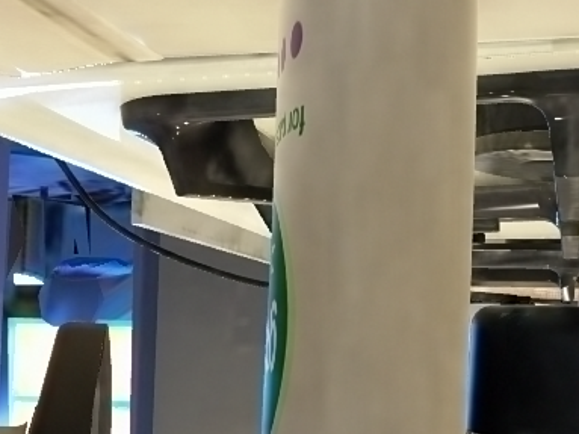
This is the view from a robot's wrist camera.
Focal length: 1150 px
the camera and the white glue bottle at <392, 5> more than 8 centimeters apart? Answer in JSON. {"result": true}
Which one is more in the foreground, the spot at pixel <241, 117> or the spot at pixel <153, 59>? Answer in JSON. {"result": "spot at pixel <153, 59>"}
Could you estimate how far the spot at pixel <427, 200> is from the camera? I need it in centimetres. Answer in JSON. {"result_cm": 14.9}
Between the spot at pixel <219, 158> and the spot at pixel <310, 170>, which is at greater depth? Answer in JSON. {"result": "spot at pixel <219, 158>"}
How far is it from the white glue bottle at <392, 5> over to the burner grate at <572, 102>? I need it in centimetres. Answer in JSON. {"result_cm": 14.0}
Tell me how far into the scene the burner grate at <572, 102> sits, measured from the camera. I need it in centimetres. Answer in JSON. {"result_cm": 28.0}
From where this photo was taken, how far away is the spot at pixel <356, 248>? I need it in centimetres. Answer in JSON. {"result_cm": 14.7}
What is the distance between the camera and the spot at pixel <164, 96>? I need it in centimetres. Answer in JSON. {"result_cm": 30.1}
